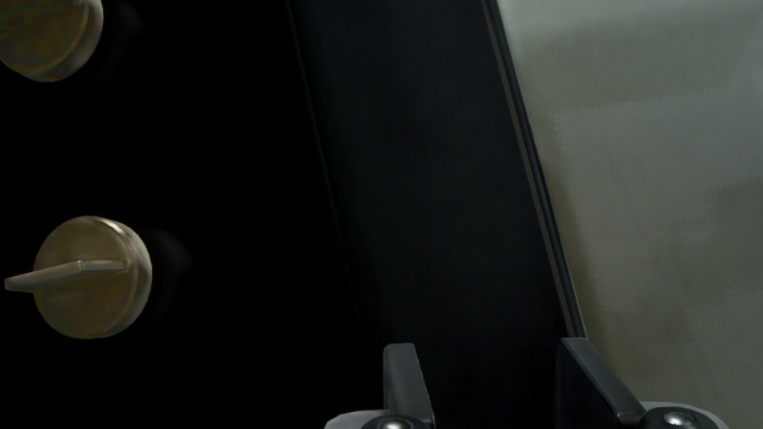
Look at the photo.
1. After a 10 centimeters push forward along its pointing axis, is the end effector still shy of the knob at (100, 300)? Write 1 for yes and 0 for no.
0
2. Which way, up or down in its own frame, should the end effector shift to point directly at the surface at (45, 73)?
To aim directly at the surface at (45, 73), the end effector must shift, in its own frame, up.
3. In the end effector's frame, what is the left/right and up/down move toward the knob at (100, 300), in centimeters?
Move the gripper 10.7 centimeters to the left and 1.0 centimeters down.
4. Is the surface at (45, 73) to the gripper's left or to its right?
Left, that's it.
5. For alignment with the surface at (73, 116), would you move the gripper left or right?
Hmm, left.
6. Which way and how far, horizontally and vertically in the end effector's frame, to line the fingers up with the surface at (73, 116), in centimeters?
To line the gripper up with the surface at (73, 116) in its own frame, it should move 12.7 centimeters to the left and 4.4 centimeters up.
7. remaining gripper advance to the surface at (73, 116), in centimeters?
Approximately 13.0 centimeters.
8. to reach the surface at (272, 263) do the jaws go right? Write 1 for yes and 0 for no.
0
